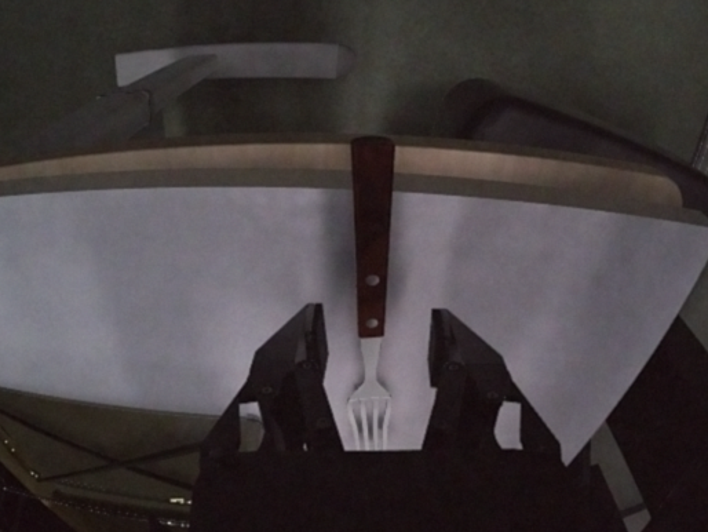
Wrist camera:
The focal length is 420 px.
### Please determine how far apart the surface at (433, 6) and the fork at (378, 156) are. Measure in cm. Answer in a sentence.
In the real scene, the surface at (433, 6) and the fork at (378, 156) are separated by 66cm, point to point.

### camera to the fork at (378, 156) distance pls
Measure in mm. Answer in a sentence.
The z-distance from the camera to the fork at (378, 156) is 150mm.

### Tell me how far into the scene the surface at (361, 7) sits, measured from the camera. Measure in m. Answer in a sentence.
The estimated depth of the surface at (361, 7) from the camera is 0.64m.

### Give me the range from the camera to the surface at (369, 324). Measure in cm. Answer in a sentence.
Seen from the camera, the surface at (369, 324) lies at a depth of 20cm.

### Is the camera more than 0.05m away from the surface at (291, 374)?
yep

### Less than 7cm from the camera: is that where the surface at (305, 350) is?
nope

